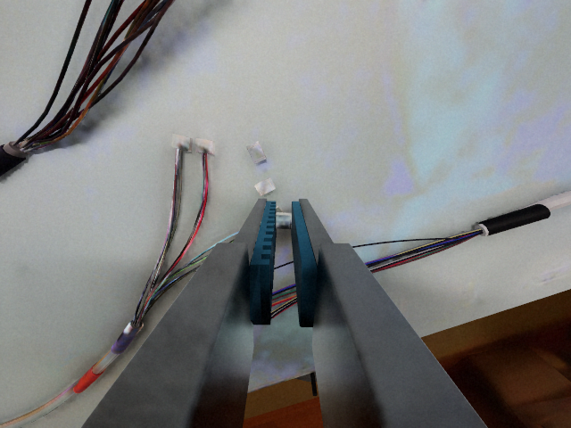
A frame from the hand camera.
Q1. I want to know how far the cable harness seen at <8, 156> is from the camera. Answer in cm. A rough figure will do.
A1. roughly 9 centimeters

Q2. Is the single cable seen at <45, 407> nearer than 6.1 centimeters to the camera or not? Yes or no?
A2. no

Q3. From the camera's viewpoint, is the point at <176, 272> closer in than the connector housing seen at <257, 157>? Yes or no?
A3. no

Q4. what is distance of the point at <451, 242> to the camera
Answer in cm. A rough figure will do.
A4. roughly 11 centimeters

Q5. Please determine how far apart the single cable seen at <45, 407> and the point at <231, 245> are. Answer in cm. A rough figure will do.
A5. roughly 24 centimeters

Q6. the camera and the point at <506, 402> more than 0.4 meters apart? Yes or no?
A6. yes

